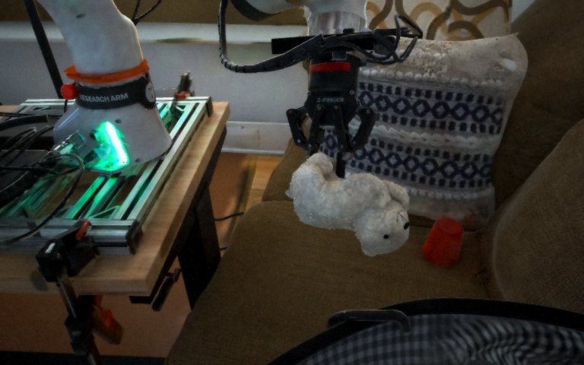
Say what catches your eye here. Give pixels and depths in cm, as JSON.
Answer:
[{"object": "red cup", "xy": [445, 249], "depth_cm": 94.0}, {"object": "white teddy bear", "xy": [378, 226], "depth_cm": 54.5}]

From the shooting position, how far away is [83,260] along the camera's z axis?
0.620 metres

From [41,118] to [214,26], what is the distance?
1.585m

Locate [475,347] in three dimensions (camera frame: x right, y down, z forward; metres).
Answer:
(0.121, 0.109, 0.295)

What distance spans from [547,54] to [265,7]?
2.412ft

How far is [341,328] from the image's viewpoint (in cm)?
26.5

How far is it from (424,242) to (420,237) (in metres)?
0.022

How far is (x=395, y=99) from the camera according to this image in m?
0.992

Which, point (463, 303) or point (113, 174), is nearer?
point (463, 303)

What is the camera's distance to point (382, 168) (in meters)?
1.081

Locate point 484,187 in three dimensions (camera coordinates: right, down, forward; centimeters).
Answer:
(44.1, 1.1, 102.6)

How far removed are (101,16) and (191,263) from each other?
1.647ft

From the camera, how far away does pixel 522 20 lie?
50.86 inches

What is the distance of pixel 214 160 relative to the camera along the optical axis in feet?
3.287

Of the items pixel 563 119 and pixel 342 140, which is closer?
pixel 342 140

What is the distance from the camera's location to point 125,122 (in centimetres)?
75.1

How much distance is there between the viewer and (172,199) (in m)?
0.765

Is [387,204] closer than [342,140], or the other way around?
[387,204]
